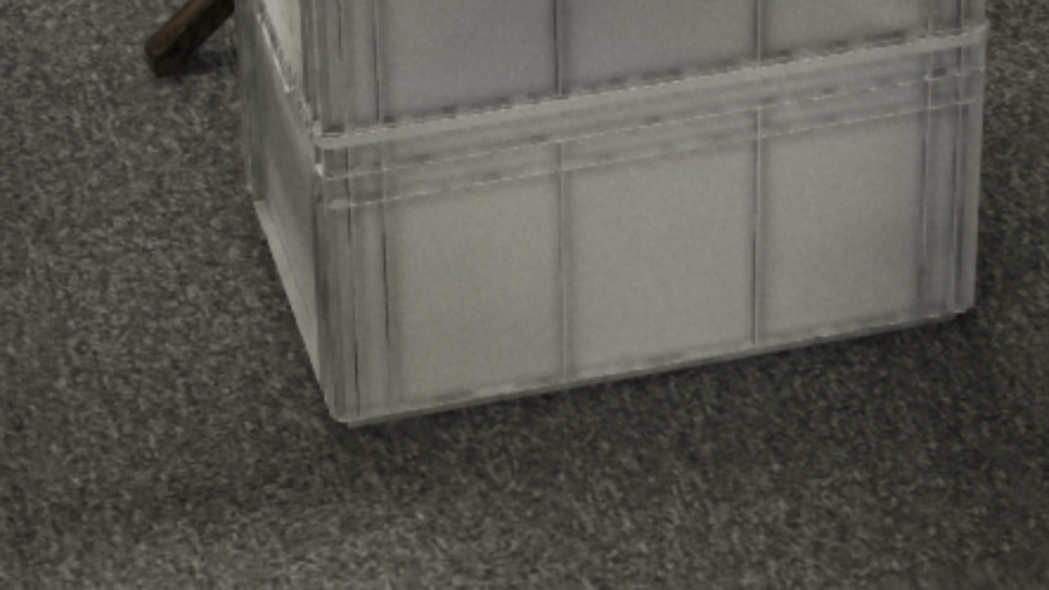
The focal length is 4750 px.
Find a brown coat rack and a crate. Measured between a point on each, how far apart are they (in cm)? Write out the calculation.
Brown coat rack: at (176, 41), depth ~ 459.2 cm
Crate: at (803, 254), depth ~ 420.4 cm
Gap across the image ~ 63.1 cm
Depth gap = 459.2 - 420.4 = 38.8 cm
Total distance = sqrt(gap across the image**2 + depth gap**2) = sqrt(63.1**2 + 38.8**2) = 74.1 cm
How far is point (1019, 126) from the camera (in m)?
4.555
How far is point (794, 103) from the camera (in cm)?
409.3
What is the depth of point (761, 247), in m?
4.185
